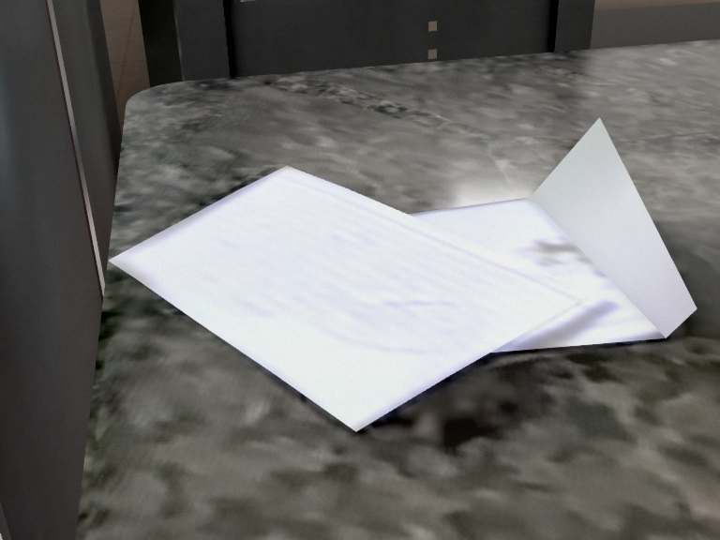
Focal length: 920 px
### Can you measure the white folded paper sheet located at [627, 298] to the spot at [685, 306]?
Approx. 2.2 cm

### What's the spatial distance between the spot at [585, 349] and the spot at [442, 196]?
Approx. 12.4 cm

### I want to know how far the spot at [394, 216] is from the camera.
Approx. 38.4 cm

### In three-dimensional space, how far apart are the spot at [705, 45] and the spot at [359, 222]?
Approx. 33.1 cm

